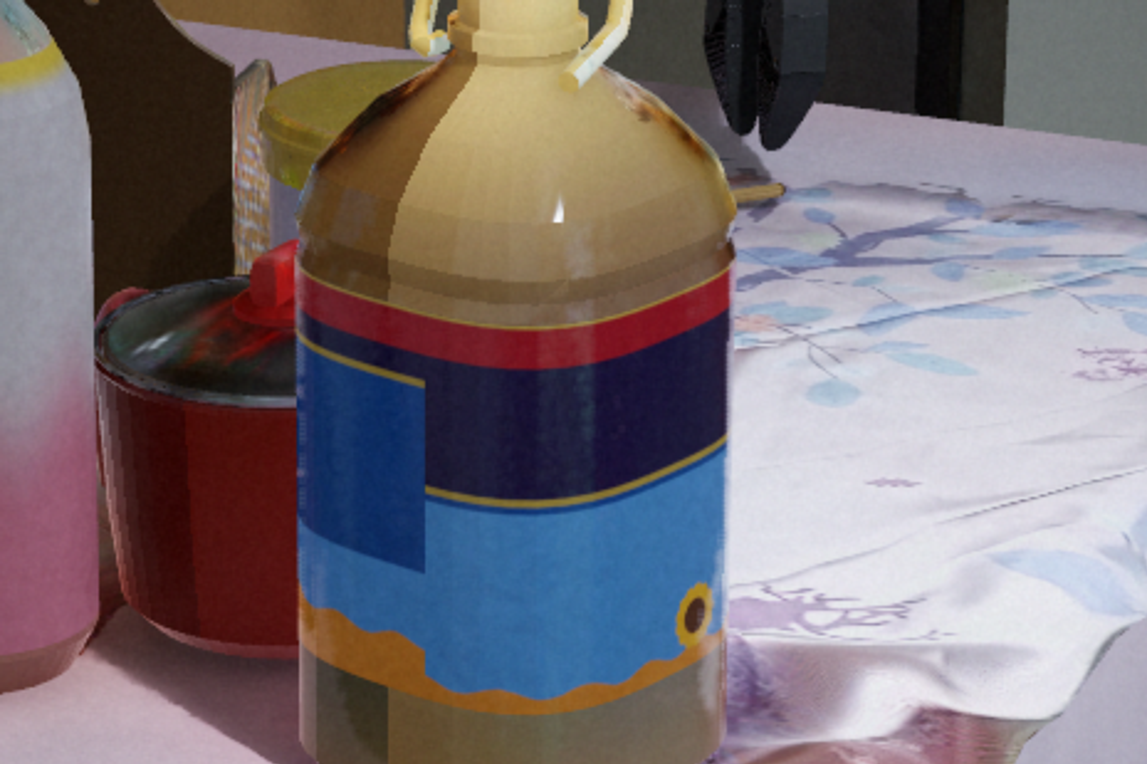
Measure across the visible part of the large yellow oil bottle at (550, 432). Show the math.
True size ≈ 16.7 cm
Endpoints: (296, 432), (731, 432)
Size in the image = 731 − 296 = 435 px
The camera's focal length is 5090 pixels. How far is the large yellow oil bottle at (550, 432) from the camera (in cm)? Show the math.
Distance from the camera = focal length × true size / size in the image = 5090 × 16.7 / 435 = 195.4 cm
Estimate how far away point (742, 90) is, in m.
2.69
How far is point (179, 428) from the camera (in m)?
2.08
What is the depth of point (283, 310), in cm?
211.7
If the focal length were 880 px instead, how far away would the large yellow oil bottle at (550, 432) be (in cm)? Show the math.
Distance from the camera = focal length × true size / size in the image = 880 × 16.7 / 435 = 33.8 cm
